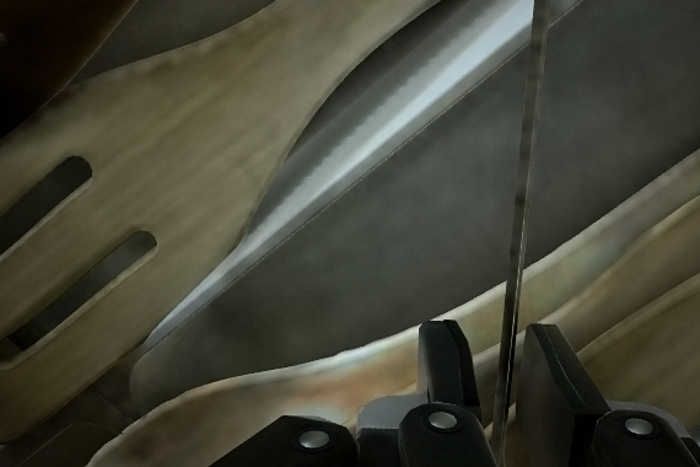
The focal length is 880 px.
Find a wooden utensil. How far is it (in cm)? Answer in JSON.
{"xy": [181, 125], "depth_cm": 19.1}
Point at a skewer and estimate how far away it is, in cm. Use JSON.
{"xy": [516, 253], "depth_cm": 16.4}
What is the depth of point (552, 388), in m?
0.149
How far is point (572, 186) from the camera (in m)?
0.215
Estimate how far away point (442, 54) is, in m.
0.181
